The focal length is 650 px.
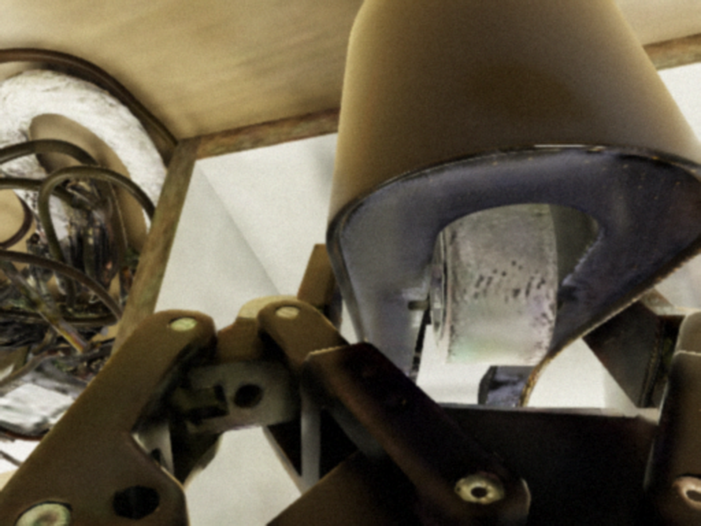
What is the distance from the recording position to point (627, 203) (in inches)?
3.78

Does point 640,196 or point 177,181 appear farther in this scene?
point 177,181

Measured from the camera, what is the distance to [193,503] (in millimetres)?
231

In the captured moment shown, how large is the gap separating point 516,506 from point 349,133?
0.063m

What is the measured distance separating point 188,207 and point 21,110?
0.073 meters

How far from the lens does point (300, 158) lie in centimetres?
26.5

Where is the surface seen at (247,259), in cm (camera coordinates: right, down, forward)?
(-4.8, -0.2, 30.5)

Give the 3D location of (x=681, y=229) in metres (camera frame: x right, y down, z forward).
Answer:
(0.053, -0.005, 0.105)

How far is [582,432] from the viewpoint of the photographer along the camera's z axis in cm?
9.5

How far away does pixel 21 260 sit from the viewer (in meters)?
0.272

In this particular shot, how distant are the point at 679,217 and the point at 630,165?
21mm

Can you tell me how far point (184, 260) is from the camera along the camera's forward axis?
0.248 meters

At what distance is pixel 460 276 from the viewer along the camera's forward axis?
0.404ft

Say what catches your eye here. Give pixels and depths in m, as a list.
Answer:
- looped black cords (144, 197): 0.269 m

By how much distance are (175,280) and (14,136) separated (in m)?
0.094

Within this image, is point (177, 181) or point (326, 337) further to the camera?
point (177, 181)

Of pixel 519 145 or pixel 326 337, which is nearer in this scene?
pixel 519 145

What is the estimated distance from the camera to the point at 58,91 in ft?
0.806
